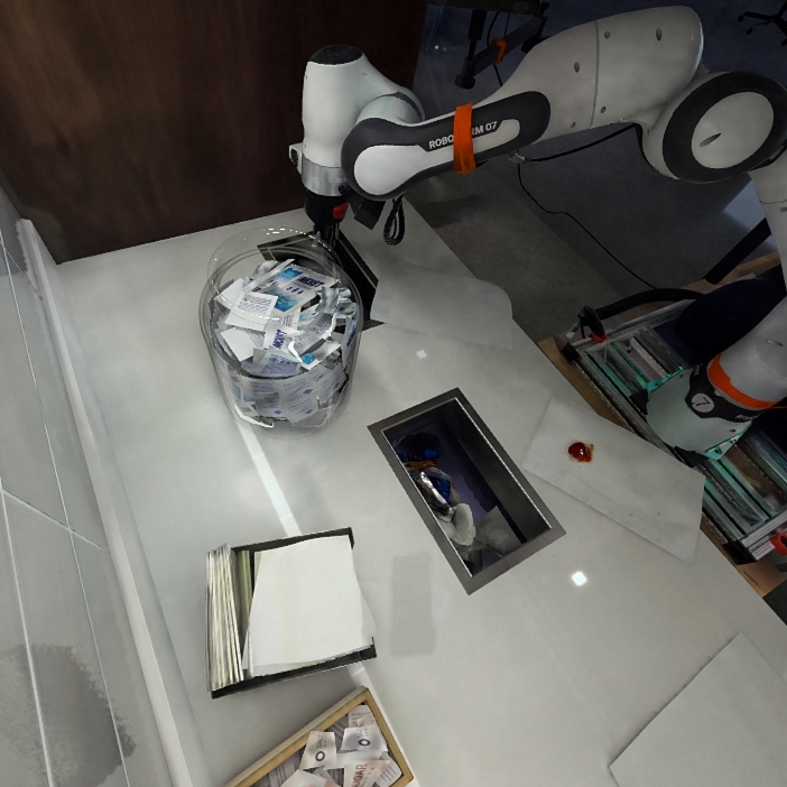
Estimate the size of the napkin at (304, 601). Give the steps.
Actual span: about 12.0 cm
Edges: (250, 615), (359, 589)
Span in pixels = sqrt((359 - 250)^2 + (615 - 589)^2) = 112 px
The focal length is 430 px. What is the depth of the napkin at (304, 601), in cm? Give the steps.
Depth = focal length * actual span / span in pixels = 430 * 12.0 / 112 = 46.1 cm
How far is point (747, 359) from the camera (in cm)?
67.3
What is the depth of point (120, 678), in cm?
36.8
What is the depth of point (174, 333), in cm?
76.2
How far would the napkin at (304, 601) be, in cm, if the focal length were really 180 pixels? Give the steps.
Depth = focal length * actual span / span in pixels = 180 * 12.0 / 112 = 19.3 cm
